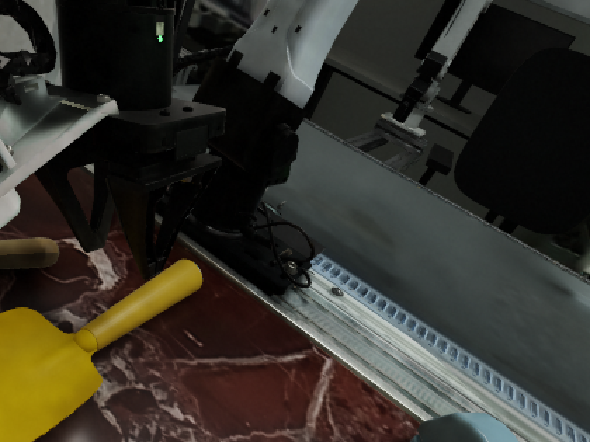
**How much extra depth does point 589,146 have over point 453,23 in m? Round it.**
0.72 m

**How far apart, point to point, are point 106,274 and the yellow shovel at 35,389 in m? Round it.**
0.12 m

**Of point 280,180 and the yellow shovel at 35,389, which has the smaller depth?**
the yellow shovel at 35,389

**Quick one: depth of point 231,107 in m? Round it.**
0.36 m

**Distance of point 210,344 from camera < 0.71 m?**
yes

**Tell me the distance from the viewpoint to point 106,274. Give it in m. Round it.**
0.34 m

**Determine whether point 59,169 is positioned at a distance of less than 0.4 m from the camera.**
yes

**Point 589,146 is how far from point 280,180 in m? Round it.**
1.60 m

